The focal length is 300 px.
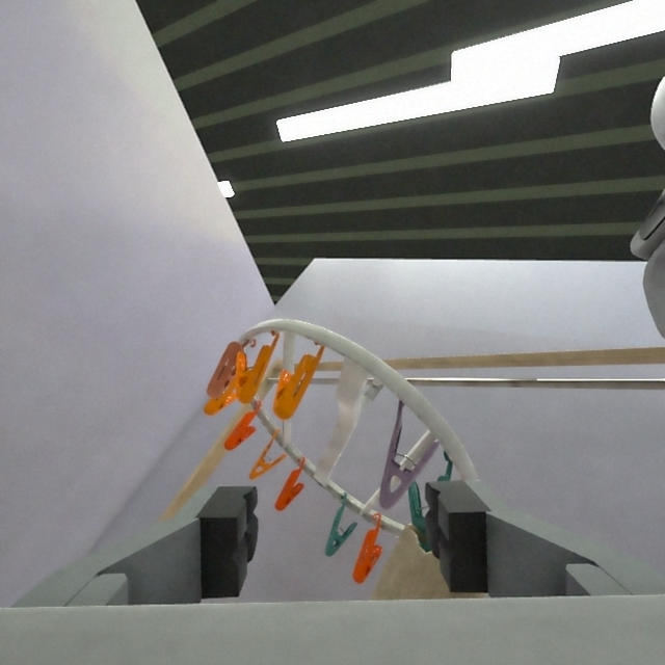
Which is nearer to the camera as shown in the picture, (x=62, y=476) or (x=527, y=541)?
(x=527, y=541)

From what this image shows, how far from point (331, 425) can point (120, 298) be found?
0.50 metres

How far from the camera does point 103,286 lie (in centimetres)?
56.1

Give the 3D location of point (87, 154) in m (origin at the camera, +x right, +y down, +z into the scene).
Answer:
(-0.426, -0.310, 0.522)

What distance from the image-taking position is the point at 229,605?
3.5 centimetres

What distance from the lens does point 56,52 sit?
0.47 metres

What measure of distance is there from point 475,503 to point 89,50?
2.684 feet

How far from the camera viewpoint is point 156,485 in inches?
25.44

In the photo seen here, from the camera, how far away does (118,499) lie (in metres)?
0.62

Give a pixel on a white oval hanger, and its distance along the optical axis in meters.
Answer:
(292,388), 0.225 meters

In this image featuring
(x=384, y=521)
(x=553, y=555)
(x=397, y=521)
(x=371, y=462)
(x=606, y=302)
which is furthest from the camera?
(x=606, y=302)

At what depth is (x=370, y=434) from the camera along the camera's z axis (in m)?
0.62

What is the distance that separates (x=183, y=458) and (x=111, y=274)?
419mm

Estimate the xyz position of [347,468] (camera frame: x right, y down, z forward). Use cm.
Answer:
(2.9, 26.3, 58.2)

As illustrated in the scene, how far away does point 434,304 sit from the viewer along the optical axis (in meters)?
0.88

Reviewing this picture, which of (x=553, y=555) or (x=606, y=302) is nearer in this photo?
(x=553, y=555)

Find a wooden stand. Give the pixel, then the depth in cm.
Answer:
(627, 357), 28.6 cm

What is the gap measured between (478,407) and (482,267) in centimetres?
53.4

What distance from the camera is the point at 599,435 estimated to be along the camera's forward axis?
0.53 metres
